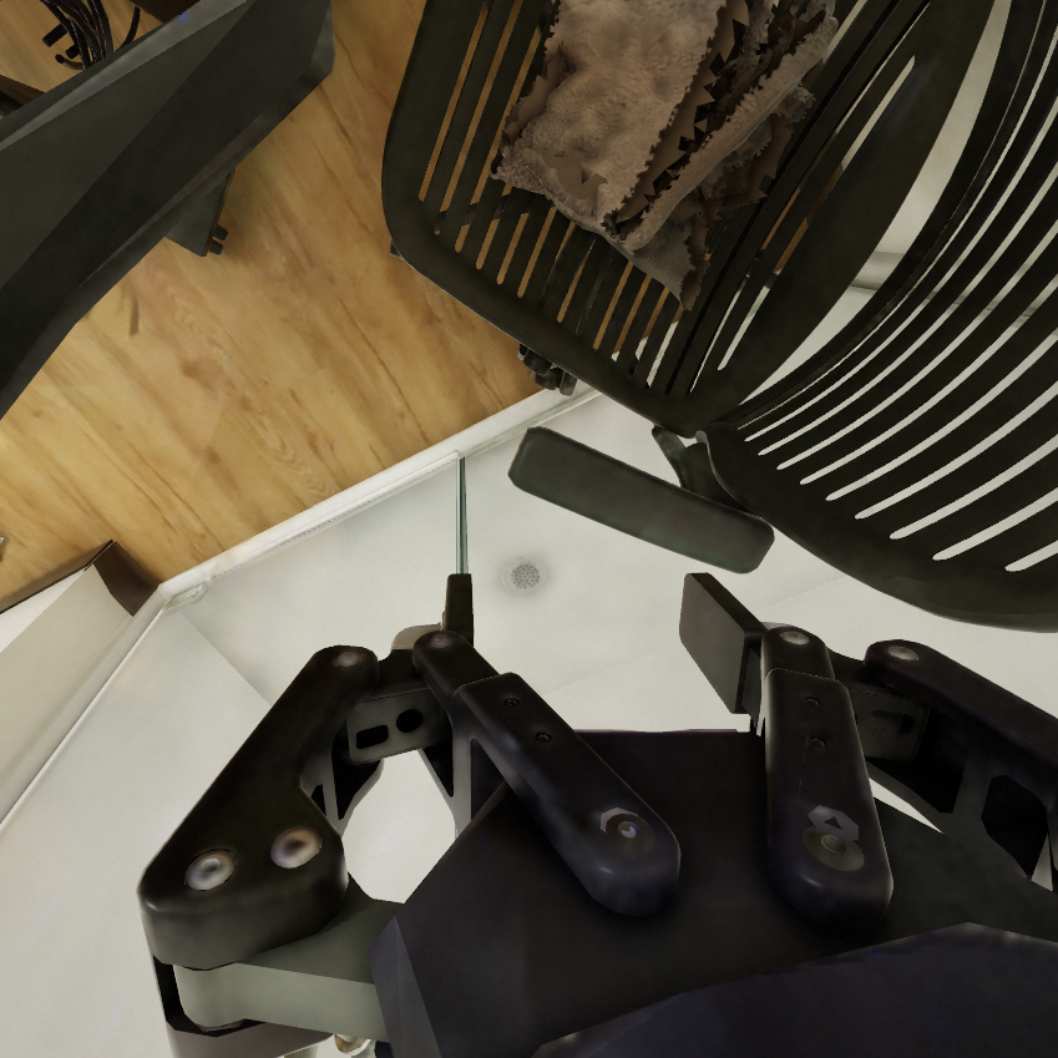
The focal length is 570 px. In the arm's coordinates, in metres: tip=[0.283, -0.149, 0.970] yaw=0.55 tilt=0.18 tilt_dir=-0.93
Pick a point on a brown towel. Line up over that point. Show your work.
Brown towel: pixel (664, 72)
Going straight down, the gripper lands at: (475, 282)
Offset right in the picture ≈ 0.116 m
Offset up in the picture ≈ 0.193 m
Picture right, in the arm's axes = (cos(yaw), sin(yaw)) = (cos(0.55), sin(0.55)) = (0.853, 0.523)
Picture up, in the arm's axes = (-sin(yaw), cos(yaw)) = (-0.523, 0.853)
Move = offset right · picture right + offset up · picture up = 0.116 · (0.853, 0.523) + 0.193 · (-0.523, 0.853) = (-0.002, 0.225) m
New position = tip + move = (0.283, -0.149) + (-0.002, 0.225) = (0.281, 0.076) m
Distance to move = √((-0.002)² + 0.225²) = 0.225 m
Lined up already (within 0.02 m)? 0.225 ≥ 0.02, so no
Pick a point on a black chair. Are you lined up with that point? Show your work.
Black chair: pixel (728, 529)
Going straight down, the gripper lands at: (475, 282)
Offset right in the picture ≈ 0.186 m
Offset up in the picture ≈ -0.126 m
Picture right, in the arm's axes = (cos(yaw), sin(yaw)) = (cos(0.55), sin(0.55)) = (0.853, 0.523)
Picture up, in the arm's axes = (-sin(yaw), cos(yaw)) = (-0.523, 0.853)
Move = offset right · picture right + offset up · picture up = 0.186 · (0.853, 0.523) + (-0.126) · (-0.523, 0.853) = (0.225, -0.010) m
New position = tip + move = (0.283, -0.149) + (0.225, -0.010) = (0.508, -0.159) m
Distance to move = √(0.225² + (-0.010)²) = 0.225 m
Lined up (within 0.02 m)? 0.225 ≥ 0.02, so no
